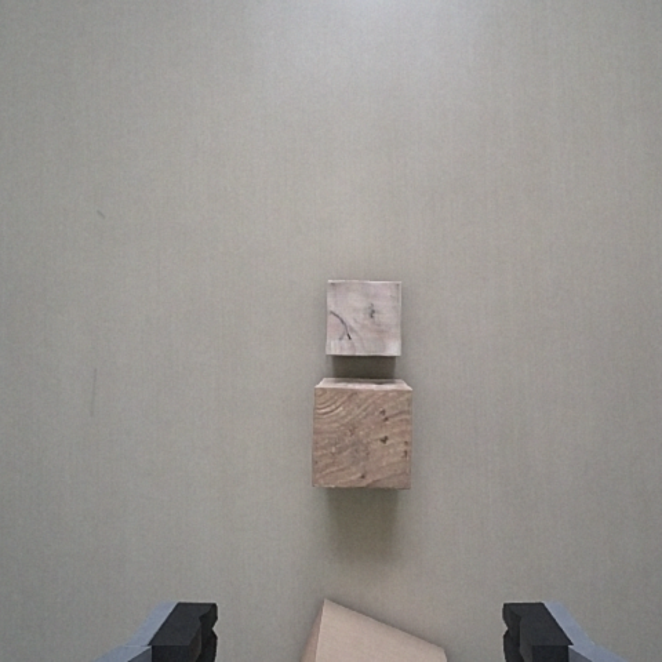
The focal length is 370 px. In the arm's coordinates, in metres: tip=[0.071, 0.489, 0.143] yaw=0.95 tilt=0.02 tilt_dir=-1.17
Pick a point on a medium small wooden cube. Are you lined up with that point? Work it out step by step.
Medium small wooden cube: at (370, 418)
Going straight down, the gripper lands at: (361, 466)
Error right in the image: about 0.004 m
Error up in the image: about 0.039 m
Image right, in the arm's axes = (cos(yaw), sin(yaw)) = (cos(0.95), sin(0.95)) = (0.582, 0.813)
Image up, in the arm's axes = (-sin(yaw), cos(yaw)) = (-0.813, 0.582)
Move = error right * image right + error up * image up = 0.004 * (0.582, 0.813) + 0.039 * (-0.813, 0.582) = (-0.029, 0.026) m
Goal = tip + move = (0.071, 0.489) + (-0.029, 0.026) = (0.042, 0.515) m
Distance to move = sqrt((-0.029)^2 + 0.026^2) = 0.039 m
Lined up (within 0.02 m)? 0.039 >= 0.02, so no
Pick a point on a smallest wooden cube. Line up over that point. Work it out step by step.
Smallest wooden cube: at (373, 312)
Going straight down, the gripper lands at: (361, 466)
Error right in the image: about 0.006 m
Error up in the image: about 0.093 m
Image right, in the arm's axes = (cos(yaw), sin(yaw)) = (cos(0.95), sin(0.95)) = (0.582, 0.813)
Image up, in the arm's axes = (-sin(yaw), cos(yaw)) = (-0.813, 0.582)
Move = error right * image right + error up * image up = 0.006 * (0.582, 0.813) + 0.093 * (-0.813, 0.582) = (-0.072, 0.059) m
Goal = tip + move = (0.071, 0.489) + (-0.072, 0.059) = (-0.001, 0.548) m
Distance to move = sqrt((-0.072)^2 + 0.059^2) = 0.093 m
Already lined up (within 0.02 m)? 0.093 >= 0.02, so no
